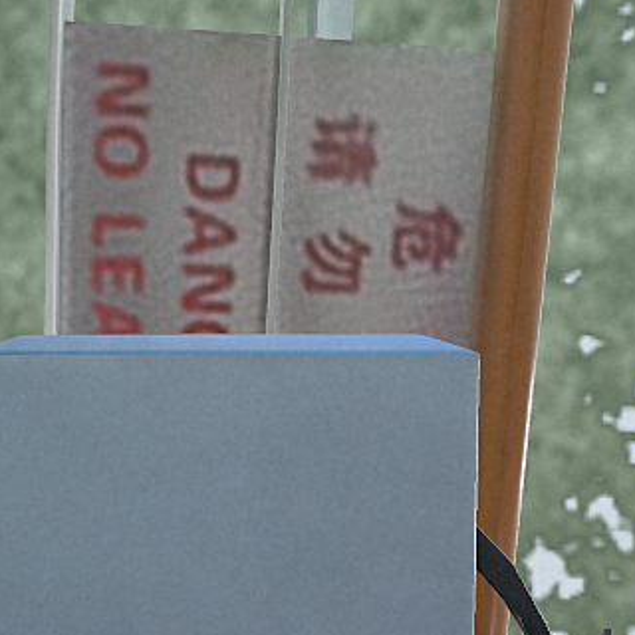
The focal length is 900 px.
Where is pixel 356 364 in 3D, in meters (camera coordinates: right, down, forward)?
(0.004, 0.005, 0.085)

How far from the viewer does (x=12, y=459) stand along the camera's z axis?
8.2 cm

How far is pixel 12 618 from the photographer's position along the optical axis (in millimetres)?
83

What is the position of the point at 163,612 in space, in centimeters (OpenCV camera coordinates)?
(-1.5, 2.8, 8.5)

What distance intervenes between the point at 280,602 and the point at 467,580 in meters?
0.018

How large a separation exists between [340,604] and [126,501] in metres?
0.023

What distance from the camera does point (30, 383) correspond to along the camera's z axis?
0.082m

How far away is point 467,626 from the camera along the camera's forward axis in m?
0.088

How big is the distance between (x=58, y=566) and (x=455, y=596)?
3.8cm

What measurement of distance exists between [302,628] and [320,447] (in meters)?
0.018

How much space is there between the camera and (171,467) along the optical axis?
8.4 centimetres

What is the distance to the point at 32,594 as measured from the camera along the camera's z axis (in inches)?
3.27

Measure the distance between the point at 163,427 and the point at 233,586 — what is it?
1.7 centimetres

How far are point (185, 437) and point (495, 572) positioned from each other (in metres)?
0.194

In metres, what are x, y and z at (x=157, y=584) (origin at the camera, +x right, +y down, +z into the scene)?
(-0.015, 0.025, 0.084)

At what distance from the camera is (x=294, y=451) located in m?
0.085

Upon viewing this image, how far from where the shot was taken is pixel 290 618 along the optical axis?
0.282 feet

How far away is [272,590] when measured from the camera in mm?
86
